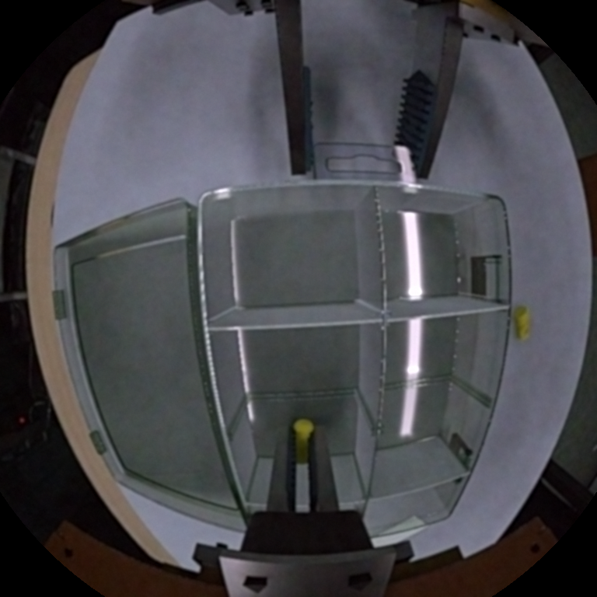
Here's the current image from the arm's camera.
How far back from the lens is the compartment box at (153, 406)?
From the viewpoint of this photo, the compartment box at (153, 406) is 11.4cm away.
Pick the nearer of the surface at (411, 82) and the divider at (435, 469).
Of the surface at (411, 82) and the divider at (435, 469), the one in front from the camera's view is the surface at (411, 82).
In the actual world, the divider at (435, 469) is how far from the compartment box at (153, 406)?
Measured in 3D, the distance from the divider at (435, 469) to the compartment box at (153, 406) is 16.7cm.
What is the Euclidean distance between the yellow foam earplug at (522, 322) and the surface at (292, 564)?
Measured point to point, the yellow foam earplug at (522, 322) and the surface at (292, 564) are 18.0cm apart.
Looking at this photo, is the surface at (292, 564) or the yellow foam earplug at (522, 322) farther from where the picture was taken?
Measured from the camera, the farther of the surface at (292, 564) and the yellow foam earplug at (522, 322) is the yellow foam earplug at (522, 322).
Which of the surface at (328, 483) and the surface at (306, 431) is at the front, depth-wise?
Comparing the surface at (328, 483) and the surface at (306, 431), the smaller distance from the camera belongs to the surface at (328, 483).
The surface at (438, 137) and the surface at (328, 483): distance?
The actual distance between the surface at (438, 137) and the surface at (328, 483) is close to 14.1cm.
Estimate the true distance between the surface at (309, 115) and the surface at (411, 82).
The direct distance between the surface at (309, 115) and the surface at (411, 82) works out to 4.7cm.
